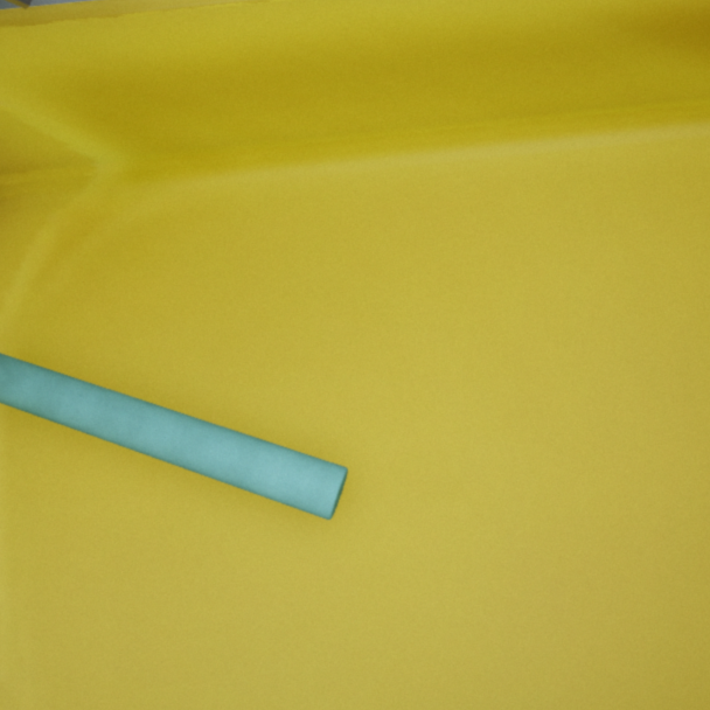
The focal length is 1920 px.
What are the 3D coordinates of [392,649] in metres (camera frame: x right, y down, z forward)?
(0.007, 0.057, 0.372)

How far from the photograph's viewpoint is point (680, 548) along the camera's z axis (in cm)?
37.5

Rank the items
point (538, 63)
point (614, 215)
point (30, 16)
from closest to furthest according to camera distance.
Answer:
point (30, 16) < point (538, 63) < point (614, 215)

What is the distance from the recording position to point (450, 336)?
1.254 feet

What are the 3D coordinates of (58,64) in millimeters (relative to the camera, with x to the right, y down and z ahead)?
(-53, -52, 344)

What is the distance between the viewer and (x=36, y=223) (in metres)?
0.387

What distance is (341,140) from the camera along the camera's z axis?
38.6 centimetres

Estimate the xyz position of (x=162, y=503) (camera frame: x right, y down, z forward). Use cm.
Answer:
(-3.8, 2.9, 37.7)

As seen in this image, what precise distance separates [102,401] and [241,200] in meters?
0.050

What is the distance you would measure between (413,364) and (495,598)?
0.049 meters

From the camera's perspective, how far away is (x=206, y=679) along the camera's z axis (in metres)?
0.372

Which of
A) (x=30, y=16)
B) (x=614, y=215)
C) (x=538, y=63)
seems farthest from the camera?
(x=614, y=215)

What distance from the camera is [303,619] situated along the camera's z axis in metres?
0.373

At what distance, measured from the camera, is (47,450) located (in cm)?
38.0

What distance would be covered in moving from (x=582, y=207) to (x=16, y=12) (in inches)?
4.79

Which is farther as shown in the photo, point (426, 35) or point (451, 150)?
point (451, 150)

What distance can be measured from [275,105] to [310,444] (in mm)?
67

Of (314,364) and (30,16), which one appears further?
(314,364)

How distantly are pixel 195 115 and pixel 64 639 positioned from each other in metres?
0.105

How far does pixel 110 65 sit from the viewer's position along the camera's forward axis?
0.346 metres

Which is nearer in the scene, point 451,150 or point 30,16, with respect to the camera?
point 30,16

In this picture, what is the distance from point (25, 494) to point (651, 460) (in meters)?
0.123

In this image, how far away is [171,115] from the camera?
0.368 meters
